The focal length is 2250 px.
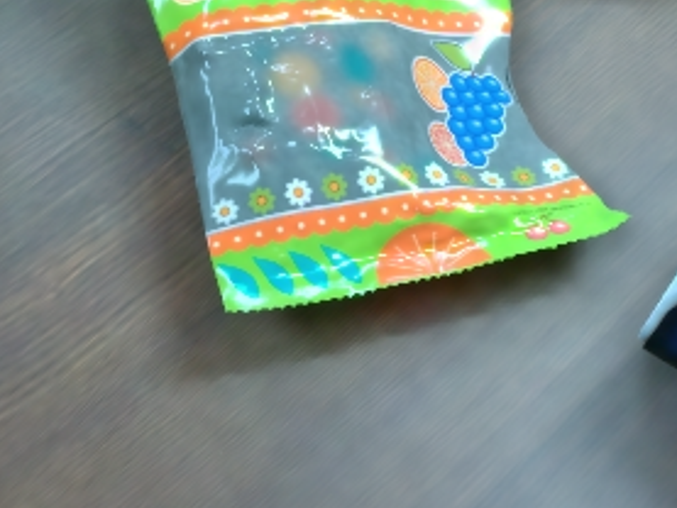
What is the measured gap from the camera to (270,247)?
2.269 feet

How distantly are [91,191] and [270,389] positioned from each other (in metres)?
0.090

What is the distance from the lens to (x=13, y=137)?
73.2 cm

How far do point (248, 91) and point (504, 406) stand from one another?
127 mm

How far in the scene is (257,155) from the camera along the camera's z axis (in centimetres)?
69.7

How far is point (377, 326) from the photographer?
0.711m

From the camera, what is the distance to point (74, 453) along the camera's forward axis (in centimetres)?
67.6

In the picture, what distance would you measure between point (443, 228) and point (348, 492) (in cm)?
8.9

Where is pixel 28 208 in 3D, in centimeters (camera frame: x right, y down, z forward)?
(-10.0, -1.4, 71.9)

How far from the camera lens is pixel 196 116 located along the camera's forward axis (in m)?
0.708

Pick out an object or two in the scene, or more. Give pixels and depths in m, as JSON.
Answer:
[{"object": "colourful candy bag", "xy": [384, 147], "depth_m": 0.707}]

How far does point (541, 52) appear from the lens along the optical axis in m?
0.775

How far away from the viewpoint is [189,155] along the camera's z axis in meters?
0.737

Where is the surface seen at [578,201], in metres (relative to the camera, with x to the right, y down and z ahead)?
(0.077, -0.017, 0.728)

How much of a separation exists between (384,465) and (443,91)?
0.430 feet
